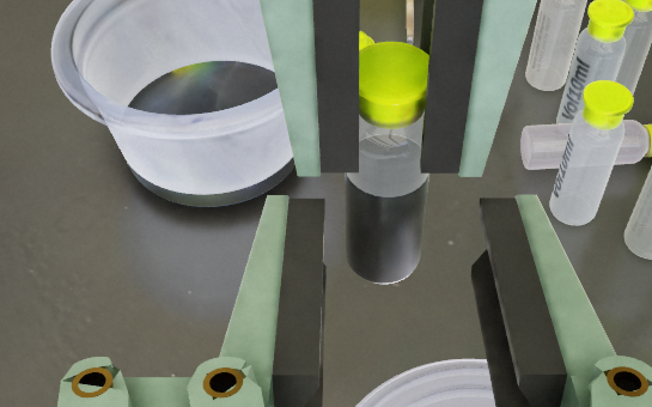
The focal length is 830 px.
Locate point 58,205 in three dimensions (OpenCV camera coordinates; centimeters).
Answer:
(-10.5, 0.1, 32.7)

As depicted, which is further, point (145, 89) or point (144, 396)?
point (145, 89)

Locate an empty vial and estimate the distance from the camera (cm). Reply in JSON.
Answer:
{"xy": [586, 164], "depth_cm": 28.7}

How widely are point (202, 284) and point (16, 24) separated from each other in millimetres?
184

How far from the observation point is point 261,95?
0.350 m

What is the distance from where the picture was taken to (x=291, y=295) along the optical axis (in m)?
0.148

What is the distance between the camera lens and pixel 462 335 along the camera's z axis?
28.5cm

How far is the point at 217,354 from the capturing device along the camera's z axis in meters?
0.283

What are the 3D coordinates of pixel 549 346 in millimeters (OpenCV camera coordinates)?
(37, 24, 136)

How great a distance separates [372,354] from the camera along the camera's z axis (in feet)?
0.921

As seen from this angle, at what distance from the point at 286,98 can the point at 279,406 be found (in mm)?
53

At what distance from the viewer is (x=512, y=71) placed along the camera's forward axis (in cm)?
14.1

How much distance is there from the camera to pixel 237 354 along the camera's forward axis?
0.135 m

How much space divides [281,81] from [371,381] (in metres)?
0.155

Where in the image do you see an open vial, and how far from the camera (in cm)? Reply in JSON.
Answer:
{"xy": [645, 238], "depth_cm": 29.5}

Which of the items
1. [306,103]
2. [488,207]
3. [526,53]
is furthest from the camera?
[526,53]

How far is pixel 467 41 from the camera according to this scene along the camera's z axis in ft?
0.450

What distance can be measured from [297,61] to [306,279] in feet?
0.129

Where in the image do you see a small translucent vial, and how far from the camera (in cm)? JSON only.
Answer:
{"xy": [565, 28], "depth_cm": 33.3}

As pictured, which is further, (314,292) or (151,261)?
(151,261)
